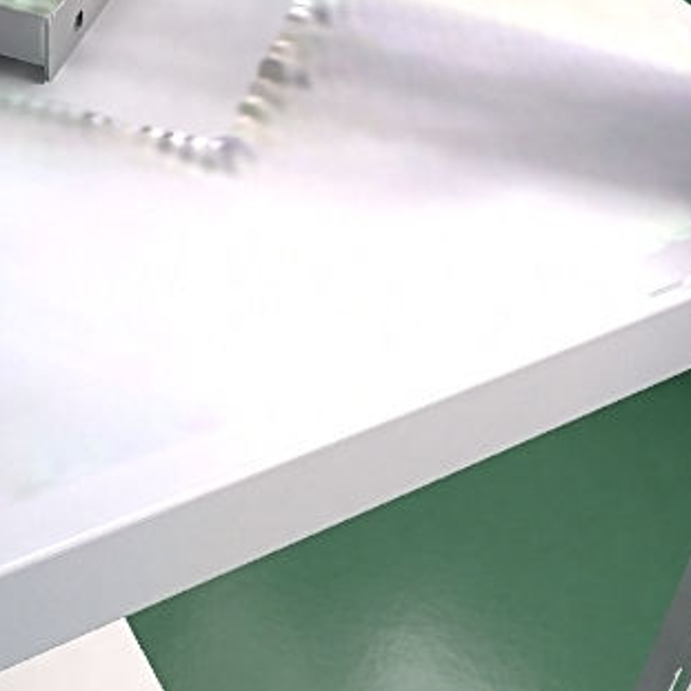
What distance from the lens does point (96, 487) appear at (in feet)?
0.583

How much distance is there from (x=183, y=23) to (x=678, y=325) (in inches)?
4.51

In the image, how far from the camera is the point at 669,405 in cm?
131.1

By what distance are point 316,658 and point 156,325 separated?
0.897 m

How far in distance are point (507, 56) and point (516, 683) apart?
87.3 centimetres

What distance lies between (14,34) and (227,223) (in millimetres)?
55

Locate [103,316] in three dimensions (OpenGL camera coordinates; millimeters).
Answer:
(-37, 5, -200)

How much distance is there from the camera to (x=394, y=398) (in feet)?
0.642

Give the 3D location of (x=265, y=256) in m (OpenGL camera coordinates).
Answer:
(-0.013, 0.015, -0.214)

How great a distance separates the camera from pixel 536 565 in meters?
1.151

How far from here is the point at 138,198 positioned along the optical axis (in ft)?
0.720

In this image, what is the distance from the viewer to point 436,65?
26.0cm

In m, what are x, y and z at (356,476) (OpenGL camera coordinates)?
(0.002, -0.020, -0.200)

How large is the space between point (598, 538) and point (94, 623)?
103.6 cm

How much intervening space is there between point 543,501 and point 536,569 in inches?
3.06

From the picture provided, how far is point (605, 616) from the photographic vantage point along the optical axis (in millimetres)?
1123

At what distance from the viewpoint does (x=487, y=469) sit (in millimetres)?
1221

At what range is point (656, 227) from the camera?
233 mm
